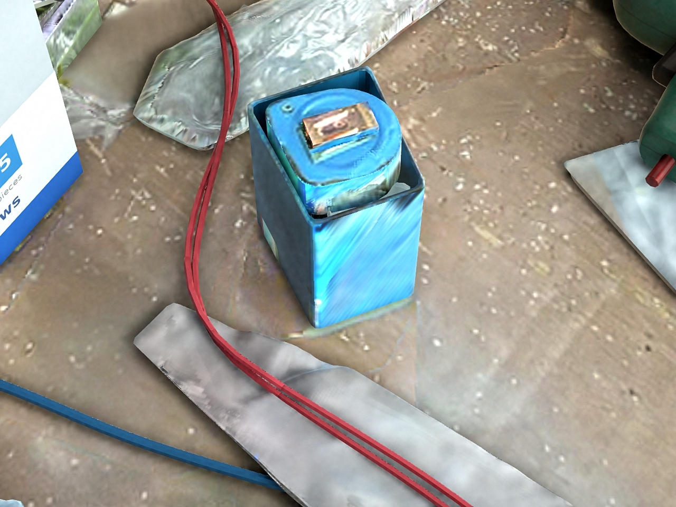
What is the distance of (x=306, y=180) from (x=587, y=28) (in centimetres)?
26.1

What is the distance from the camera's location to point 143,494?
1.866ft

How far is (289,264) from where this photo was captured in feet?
2.002

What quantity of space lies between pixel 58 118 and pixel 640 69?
326 mm

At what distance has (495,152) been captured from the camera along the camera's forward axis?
0.675 meters

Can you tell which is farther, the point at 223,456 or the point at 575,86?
the point at 575,86

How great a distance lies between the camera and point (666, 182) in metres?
0.657

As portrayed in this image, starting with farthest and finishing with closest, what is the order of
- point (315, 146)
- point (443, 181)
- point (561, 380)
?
point (443, 181)
point (561, 380)
point (315, 146)

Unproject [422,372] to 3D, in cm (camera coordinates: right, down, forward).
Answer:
(4.1, 5.8, 60.3)

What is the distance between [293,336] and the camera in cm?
61.3

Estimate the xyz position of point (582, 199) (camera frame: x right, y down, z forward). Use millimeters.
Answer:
(129, -28, 658)

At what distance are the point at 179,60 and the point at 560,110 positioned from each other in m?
0.213

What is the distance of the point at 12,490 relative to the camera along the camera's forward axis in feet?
1.868

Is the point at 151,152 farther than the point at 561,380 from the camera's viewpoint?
Yes

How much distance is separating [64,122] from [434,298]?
0.206 m

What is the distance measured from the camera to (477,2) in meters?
0.734

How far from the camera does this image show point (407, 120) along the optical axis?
68.6 centimetres
